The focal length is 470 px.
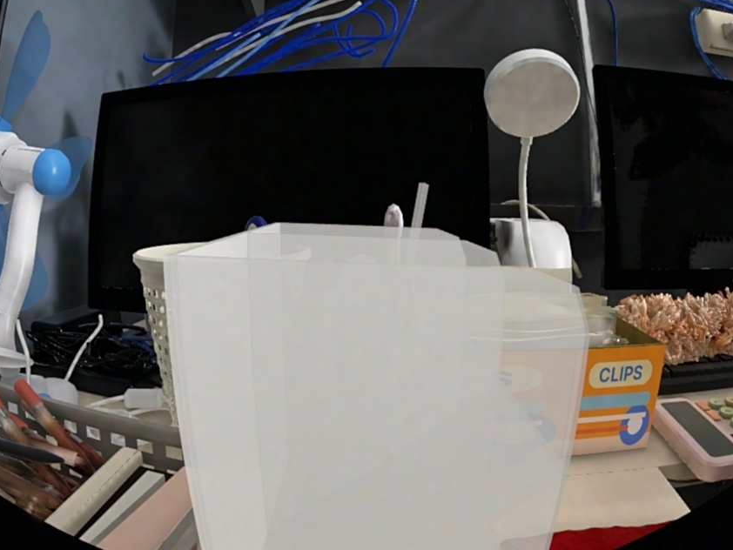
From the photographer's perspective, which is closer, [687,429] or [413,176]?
[687,429]

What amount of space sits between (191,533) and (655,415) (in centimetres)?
37.5

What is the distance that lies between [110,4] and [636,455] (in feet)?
2.78

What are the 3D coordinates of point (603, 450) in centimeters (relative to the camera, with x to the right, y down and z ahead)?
(18.6, 14.1, 31.8)

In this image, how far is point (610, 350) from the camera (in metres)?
0.31

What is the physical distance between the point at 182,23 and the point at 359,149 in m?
0.56

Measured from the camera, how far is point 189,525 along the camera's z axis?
14.7cm

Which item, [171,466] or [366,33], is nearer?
[171,466]

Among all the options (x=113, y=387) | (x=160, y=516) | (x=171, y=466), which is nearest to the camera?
(x=160, y=516)

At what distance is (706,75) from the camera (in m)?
0.62

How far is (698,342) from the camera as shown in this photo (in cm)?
42.4

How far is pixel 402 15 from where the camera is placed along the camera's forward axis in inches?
27.05

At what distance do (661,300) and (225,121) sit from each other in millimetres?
510

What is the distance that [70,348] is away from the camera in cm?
42.4

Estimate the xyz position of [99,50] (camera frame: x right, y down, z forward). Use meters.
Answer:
(-0.389, -0.322, 0.544)

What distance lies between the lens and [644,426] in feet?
1.03

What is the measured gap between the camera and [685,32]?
61.7 centimetres
